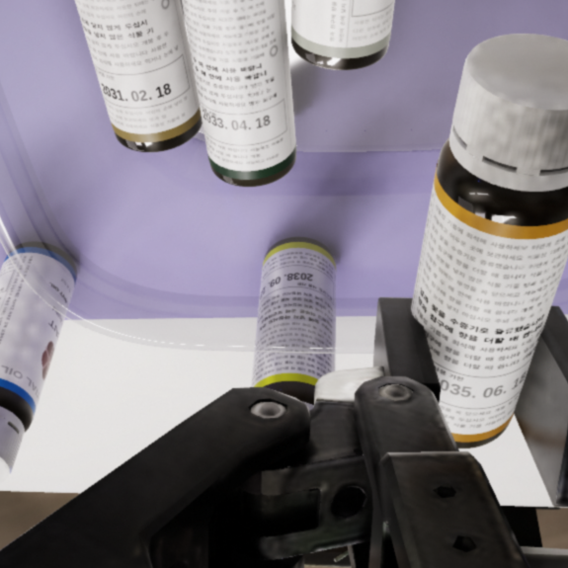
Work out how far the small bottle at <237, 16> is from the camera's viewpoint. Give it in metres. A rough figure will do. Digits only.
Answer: 0.19
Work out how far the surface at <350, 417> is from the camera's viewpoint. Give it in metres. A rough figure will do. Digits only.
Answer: 0.13
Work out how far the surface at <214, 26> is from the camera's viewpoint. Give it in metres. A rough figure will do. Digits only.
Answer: 0.19
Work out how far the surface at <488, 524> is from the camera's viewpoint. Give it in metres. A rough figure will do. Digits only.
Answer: 0.09
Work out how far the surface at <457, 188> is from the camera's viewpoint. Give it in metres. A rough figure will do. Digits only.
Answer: 0.13
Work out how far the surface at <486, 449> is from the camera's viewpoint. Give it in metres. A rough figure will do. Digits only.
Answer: 0.35
